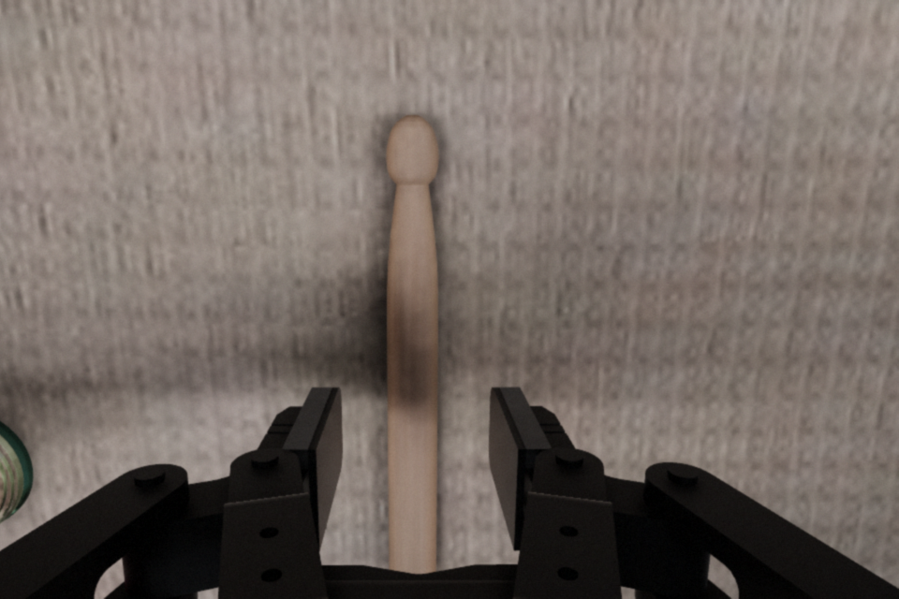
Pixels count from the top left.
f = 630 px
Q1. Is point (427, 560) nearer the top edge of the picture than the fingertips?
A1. no

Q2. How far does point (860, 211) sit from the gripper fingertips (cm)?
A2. 14.1 cm

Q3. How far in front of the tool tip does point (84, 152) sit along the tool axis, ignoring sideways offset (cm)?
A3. 3.5 cm

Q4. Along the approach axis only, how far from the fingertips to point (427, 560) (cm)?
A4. 2.6 cm

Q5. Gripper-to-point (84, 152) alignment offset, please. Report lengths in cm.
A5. left 9.0 cm / up 6.7 cm

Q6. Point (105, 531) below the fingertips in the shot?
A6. yes

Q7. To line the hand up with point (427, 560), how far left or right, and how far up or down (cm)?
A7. right 0.4 cm / down 5.4 cm

